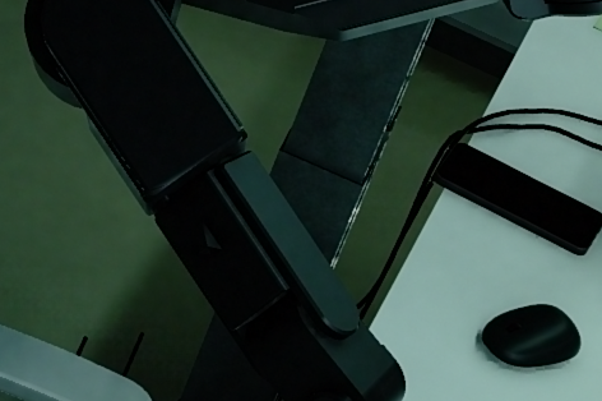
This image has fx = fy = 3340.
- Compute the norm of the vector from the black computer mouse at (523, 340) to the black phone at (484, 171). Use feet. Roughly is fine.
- 1 ft
